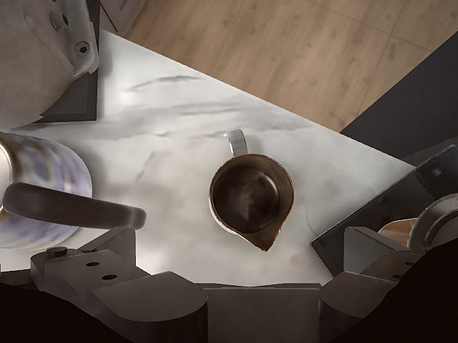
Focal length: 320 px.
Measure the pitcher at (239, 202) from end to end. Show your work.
Physical size ≈ 7.2 cm
Edges: (225, 229), (266, 156)
Size in the image = √((266 − 225)² + (229 − 156)²) = 84 px
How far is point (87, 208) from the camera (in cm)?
20.3
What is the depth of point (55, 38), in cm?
30.4
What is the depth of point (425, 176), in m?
0.32
